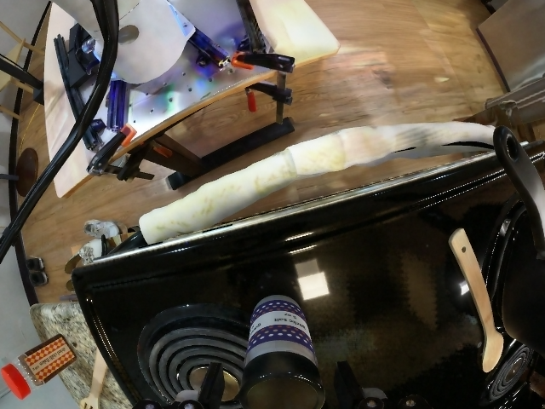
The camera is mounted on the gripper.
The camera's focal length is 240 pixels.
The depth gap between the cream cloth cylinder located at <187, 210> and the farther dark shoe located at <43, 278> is 79.3 cm.
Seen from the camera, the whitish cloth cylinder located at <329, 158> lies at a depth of 25.3 cm.
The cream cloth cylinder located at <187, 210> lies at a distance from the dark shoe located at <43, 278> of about 181.1 cm.
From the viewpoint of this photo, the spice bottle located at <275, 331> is 13.4 cm away.
